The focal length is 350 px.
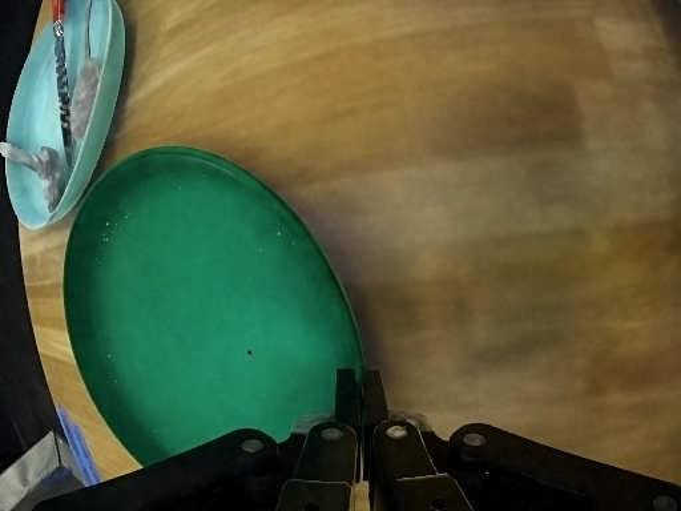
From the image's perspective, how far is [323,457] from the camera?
6.6 cm

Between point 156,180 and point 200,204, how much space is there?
30 mm

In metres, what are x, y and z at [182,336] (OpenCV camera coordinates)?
(-0.077, 0.039, 0.157)

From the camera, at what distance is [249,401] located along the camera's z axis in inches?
5.86

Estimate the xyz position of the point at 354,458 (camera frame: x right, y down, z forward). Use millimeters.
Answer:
(3, 43, 66)

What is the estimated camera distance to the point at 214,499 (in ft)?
0.210

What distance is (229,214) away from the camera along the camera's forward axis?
0.459 feet

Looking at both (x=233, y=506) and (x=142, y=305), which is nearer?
(x=233, y=506)

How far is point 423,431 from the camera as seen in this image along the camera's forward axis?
8.4 cm

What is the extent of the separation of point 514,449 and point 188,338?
14.6 cm

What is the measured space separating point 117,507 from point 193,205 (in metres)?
0.126

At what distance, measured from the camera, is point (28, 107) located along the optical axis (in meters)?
0.210

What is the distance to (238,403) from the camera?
0.496 feet

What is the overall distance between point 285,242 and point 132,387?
146 millimetres

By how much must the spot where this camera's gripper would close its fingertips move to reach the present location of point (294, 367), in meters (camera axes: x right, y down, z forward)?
(-0.025, -0.004, 0.017)

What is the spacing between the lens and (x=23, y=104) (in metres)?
0.205

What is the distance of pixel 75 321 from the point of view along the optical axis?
16.9 centimetres

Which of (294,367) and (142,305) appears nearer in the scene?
(294,367)

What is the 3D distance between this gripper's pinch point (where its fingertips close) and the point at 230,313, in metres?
0.064

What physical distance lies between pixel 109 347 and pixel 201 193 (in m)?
0.126

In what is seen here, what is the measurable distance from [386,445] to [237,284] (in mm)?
94

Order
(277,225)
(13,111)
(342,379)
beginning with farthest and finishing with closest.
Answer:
(13,111) > (277,225) > (342,379)

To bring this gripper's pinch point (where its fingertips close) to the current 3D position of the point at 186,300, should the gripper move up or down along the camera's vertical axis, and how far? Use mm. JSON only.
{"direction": "up", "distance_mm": 29}

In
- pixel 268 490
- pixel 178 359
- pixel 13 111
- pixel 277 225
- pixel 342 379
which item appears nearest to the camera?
pixel 268 490

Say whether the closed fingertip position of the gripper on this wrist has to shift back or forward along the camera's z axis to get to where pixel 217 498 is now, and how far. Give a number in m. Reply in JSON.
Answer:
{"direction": "back", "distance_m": 0.057}

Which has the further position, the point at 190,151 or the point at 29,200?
the point at 29,200

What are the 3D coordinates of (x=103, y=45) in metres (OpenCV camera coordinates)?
(-0.160, -0.141, 0.168)
